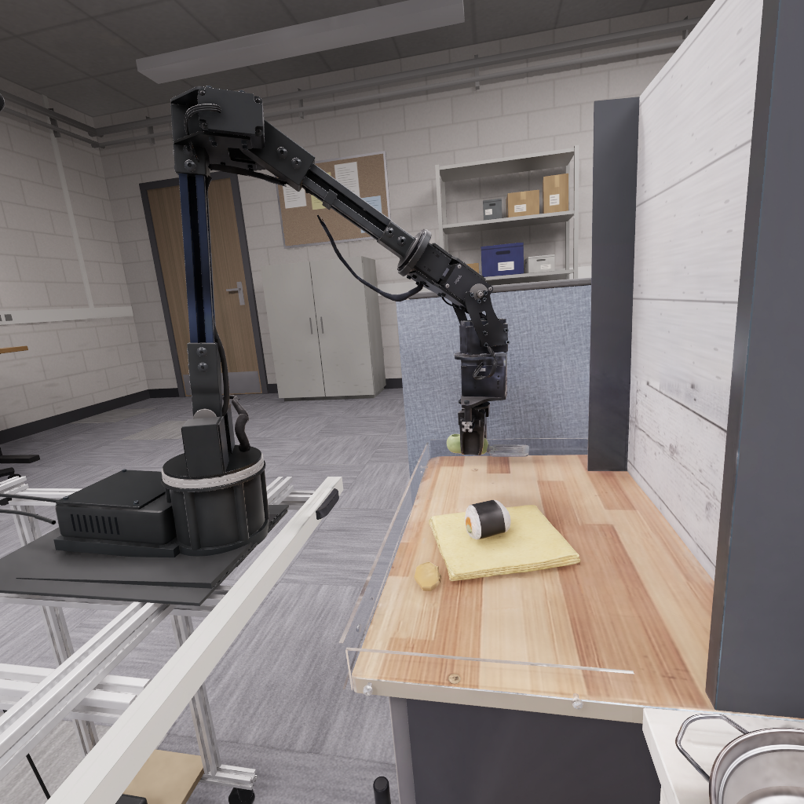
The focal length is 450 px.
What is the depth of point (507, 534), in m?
0.415
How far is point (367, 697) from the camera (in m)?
0.971
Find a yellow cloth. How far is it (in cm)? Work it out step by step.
Pixel: (524, 555)
Opposite edges: (439, 549), (559, 533)
Apparent size = sqrt((559 - 439)^2 + (549 - 533)^2) = 121 px
Real size ≈ 11.0 cm
Distance from the camera = focal length * real size / apparent size = 450 * 11.0 / 121 = 40.9 cm
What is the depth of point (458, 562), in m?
0.378
